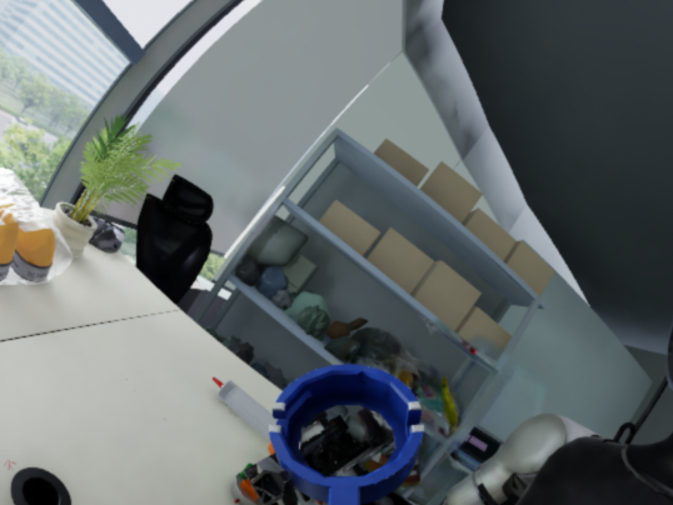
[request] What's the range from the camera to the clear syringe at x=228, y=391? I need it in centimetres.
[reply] 49.7 cm, roughly.
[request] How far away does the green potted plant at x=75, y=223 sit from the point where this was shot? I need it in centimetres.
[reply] It's 51.0 cm away.
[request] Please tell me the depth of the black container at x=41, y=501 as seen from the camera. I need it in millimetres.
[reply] I'd estimate 141 mm.
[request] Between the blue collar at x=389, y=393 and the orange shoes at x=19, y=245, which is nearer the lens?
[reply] The blue collar, it seems.
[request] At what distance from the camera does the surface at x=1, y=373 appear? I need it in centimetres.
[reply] 21.3 cm.
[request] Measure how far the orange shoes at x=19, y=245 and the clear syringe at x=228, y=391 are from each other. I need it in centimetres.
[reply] It comes to 39.4 cm.
